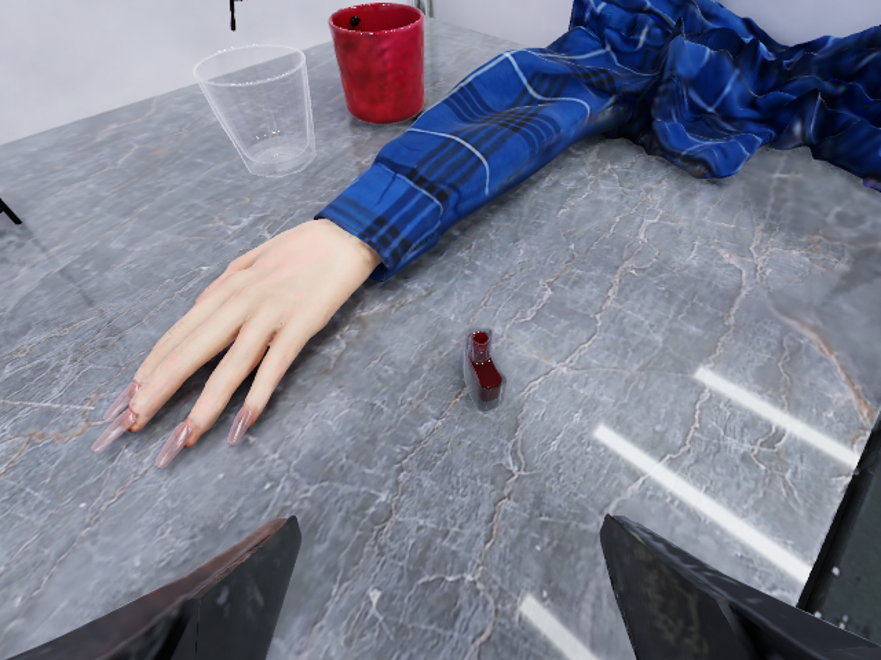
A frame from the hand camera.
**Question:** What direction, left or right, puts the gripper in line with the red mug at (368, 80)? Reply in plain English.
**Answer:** With respect to the fingers, the red mug is located on the left.

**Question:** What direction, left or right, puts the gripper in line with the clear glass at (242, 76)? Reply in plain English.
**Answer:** With respect to the fingers, the clear glass is located on the left.

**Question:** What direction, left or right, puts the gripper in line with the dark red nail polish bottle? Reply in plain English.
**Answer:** With respect to the fingers, the dark red nail polish bottle is located on the right.

